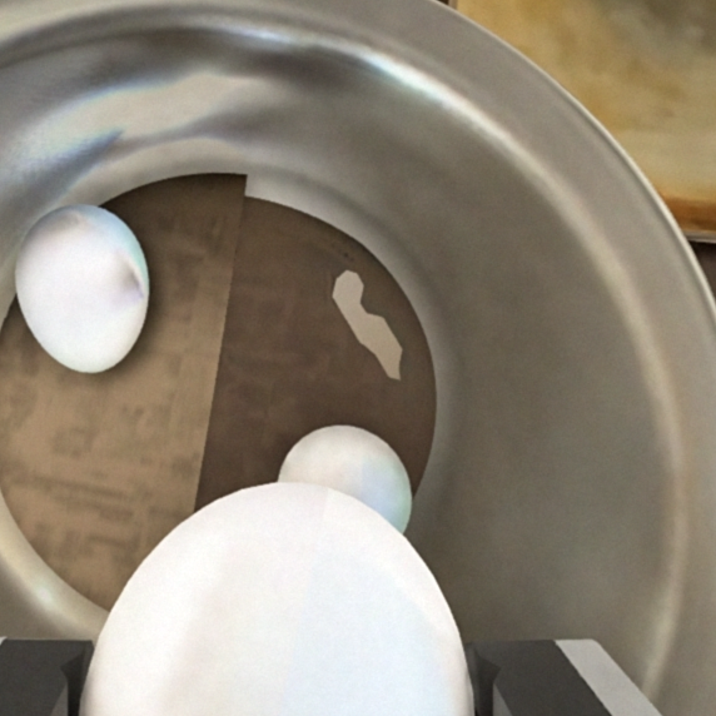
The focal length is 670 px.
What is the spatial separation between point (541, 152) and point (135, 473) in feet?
0.635

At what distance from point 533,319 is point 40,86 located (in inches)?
5.73

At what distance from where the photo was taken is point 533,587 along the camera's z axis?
21.2 centimetres

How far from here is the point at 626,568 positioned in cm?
17.9

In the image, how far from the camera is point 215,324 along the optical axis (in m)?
0.259

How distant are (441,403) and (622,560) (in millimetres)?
107

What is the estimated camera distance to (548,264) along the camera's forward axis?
17.4 centimetres

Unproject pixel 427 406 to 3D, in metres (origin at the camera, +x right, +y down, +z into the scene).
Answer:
(0.026, 0.017, 0.278)

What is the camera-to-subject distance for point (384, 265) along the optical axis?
10.56 inches

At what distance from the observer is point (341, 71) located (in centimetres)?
14.8

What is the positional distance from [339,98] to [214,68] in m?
0.033

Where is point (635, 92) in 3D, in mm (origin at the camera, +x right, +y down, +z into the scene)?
(111, -108, 270)

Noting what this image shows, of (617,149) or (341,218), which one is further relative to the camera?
(341,218)

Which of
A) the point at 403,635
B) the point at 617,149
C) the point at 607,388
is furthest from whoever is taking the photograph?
the point at 607,388

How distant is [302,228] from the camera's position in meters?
0.262

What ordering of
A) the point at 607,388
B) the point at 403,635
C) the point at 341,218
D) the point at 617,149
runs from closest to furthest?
the point at 403,635 → the point at 617,149 → the point at 607,388 → the point at 341,218

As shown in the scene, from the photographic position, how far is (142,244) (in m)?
0.251

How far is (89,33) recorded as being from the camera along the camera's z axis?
0.131m

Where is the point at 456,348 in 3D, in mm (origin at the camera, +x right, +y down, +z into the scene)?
(37, -5, 267)

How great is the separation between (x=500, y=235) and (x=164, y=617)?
141mm

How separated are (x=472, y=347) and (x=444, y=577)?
0.080 metres

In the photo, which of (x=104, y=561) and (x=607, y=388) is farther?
(x=104, y=561)
